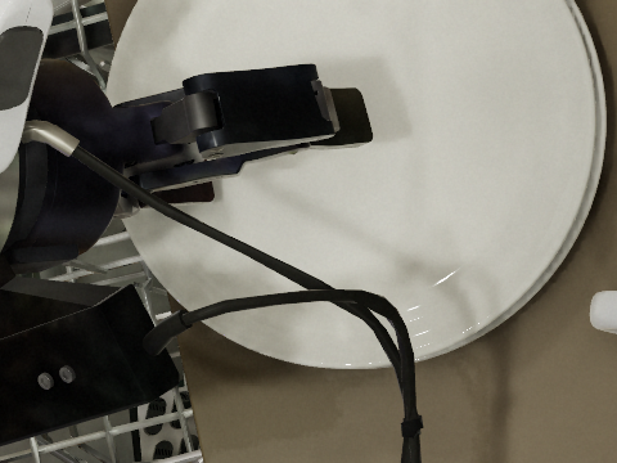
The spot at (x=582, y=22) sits 44.5 inches from the camera.
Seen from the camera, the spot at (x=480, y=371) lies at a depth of 45.1 inches.
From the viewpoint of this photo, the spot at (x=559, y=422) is 44.8 inches away.
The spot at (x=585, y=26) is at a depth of 44.5 inches.
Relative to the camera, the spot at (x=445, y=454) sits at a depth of 45.0 inches.
